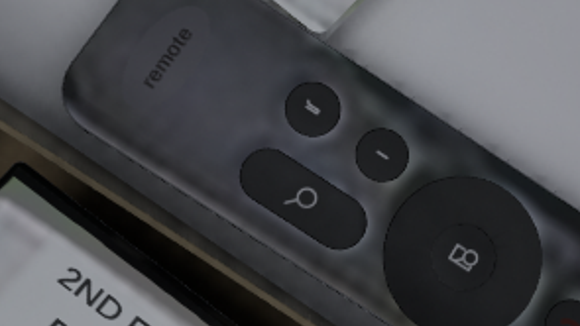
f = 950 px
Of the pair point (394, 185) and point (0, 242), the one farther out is point (394, 185).
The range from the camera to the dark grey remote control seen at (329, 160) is 22.3 cm.
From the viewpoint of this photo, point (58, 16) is 23.1 cm away.
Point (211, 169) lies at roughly 22.1 cm from the camera.
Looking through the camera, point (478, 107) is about 23.4 cm away.
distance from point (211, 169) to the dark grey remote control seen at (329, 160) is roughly 2.7 cm
